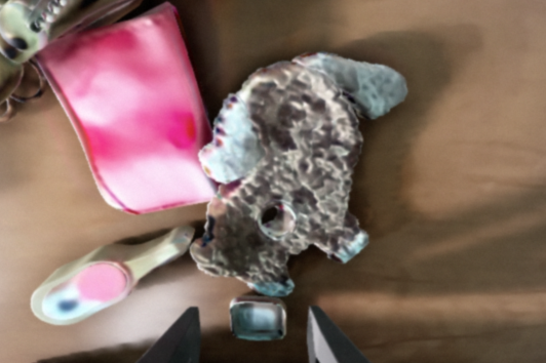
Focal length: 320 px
<question>Work out how far the gripper fingertips are from the surface at [346, 51].</question>
<answer>8.6 cm</answer>
<question>Along the gripper's own up/down axis, how far is the surface at [346, 3] from the gripper's pointing line?</question>
<answer>up by 9.2 cm</answer>
<question>Compute the distance along the gripper's forward axis from the finger tips to the surface at [346, 3].</question>
<answer>1.8 cm</answer>
<question>Sideways distance, fingertips to the surface at [346, 3]?</question>
<answer>right by 2.5 cm</answer>
